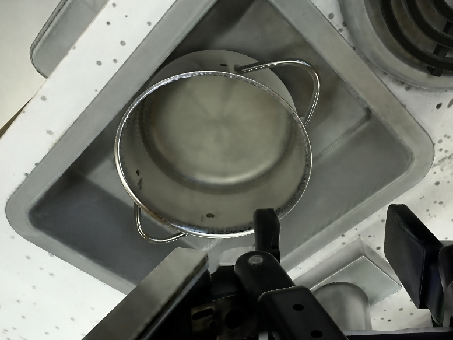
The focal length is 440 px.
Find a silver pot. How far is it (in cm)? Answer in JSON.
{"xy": [190, 159], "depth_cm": 35.9}
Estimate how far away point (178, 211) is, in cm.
33.2
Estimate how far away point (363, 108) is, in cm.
33.9
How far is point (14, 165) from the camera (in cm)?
28.3
